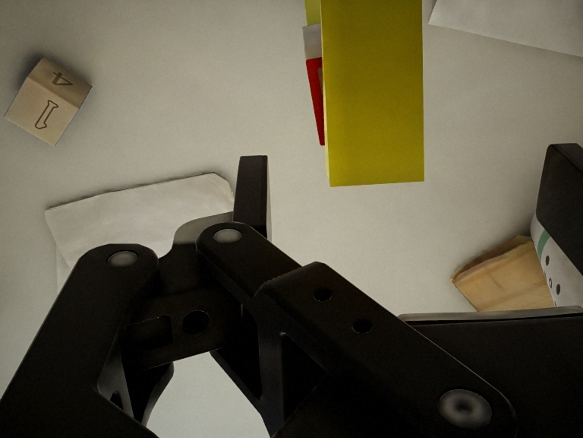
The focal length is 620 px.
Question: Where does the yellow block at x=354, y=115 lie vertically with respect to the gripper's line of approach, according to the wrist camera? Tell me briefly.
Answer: Just 0.8 cm up.

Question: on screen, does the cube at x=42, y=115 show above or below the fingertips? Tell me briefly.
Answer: In the photo, the cube at x=42, y=115 is above the fingertips.

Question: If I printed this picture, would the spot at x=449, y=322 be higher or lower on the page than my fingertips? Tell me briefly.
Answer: The spot at x=449, y=322 is lower in the picture.

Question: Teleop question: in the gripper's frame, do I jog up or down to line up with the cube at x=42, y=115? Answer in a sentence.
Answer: Move the gripper down.

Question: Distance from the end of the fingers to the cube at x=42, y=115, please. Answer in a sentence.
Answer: That's about 23.5 cm.

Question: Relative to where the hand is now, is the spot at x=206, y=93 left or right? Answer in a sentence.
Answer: Pretty sure it's left.

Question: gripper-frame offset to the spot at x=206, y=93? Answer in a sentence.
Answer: It's 7.1 cm left, 3.9 cm down and 20.0 cm forward.

